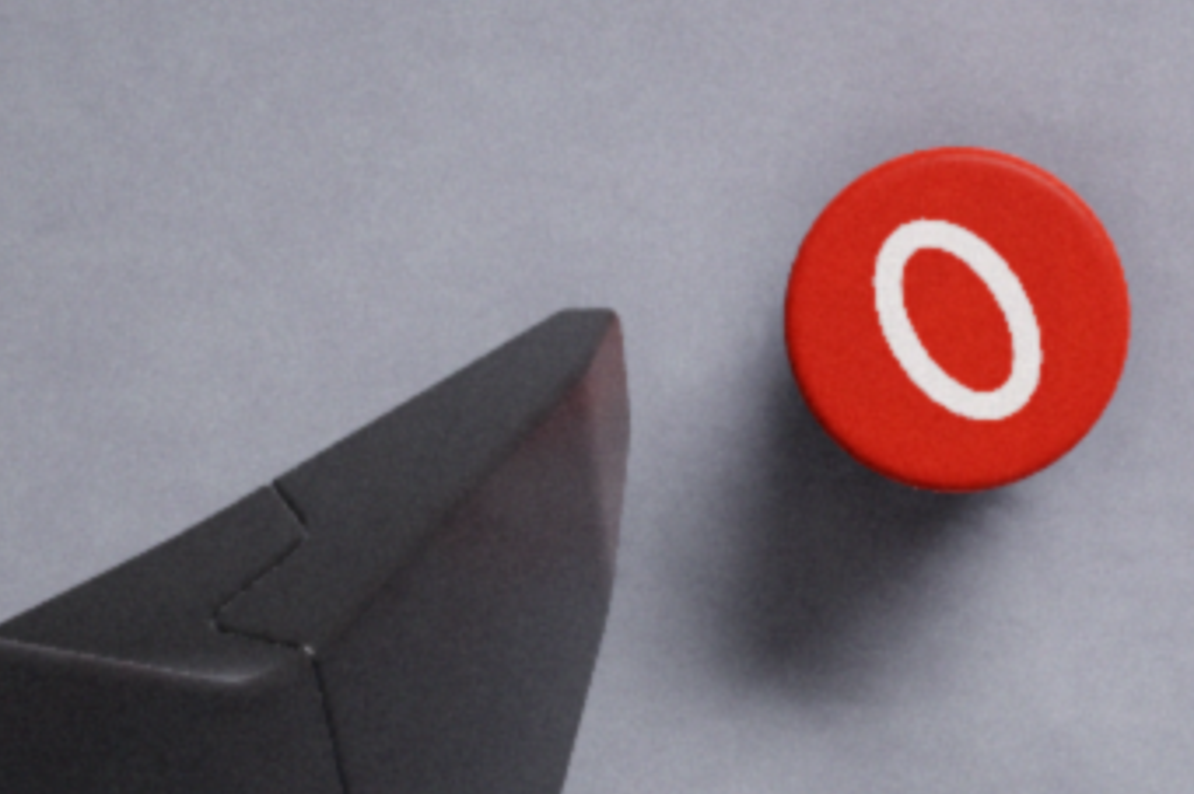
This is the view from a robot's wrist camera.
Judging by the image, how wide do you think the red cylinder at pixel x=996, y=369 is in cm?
2.8 centimetres

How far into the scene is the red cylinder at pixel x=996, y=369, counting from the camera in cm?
12.6 centimetres

